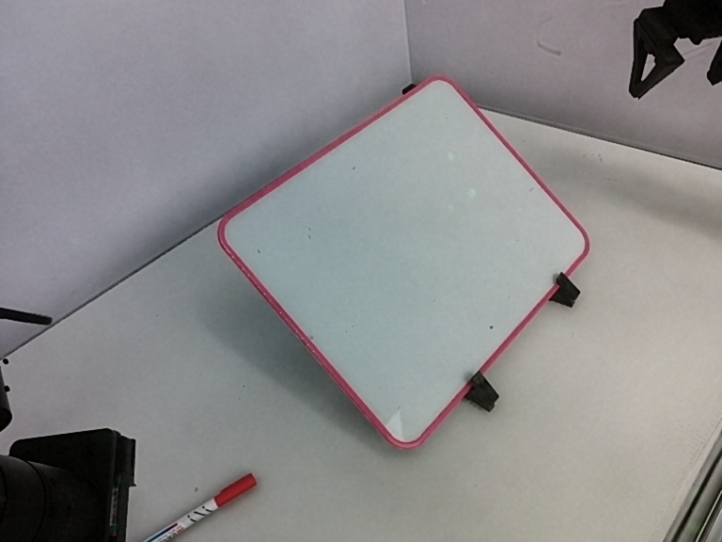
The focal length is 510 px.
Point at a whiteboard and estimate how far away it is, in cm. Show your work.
Position in the image: (412, 204)
Edge pixels: (324, 148), (500, 352)
Size in the image = √((500 − 324)² + (352 − 148)²) = 269 px
Physical size ≈ 28.1 cm
Distance from the camera = focal length × physical size ÷ size in the image = 510 × 28.1 ÷ 269 = 53.3 cm
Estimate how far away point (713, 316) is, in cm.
55.2
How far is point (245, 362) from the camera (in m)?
0.615
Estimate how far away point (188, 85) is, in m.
0.752
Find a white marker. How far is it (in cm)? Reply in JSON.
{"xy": [180, 524], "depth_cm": 47.5}
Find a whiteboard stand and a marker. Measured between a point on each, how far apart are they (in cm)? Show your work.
Whiteboard stand: pixel (486, 394), depth ≈ 49.9 cm
Marker: pixel (225, 493), depth ≈ 48.8 cm
Gap in the image plane ≈ 26.6 cm
Depth gap = 49.9 − 48.8 = 1.1 cm
Straight-line distance = √(gap in the image plane² + depth gap²) = √(26.6² + 1.1²) = 26.6 cm
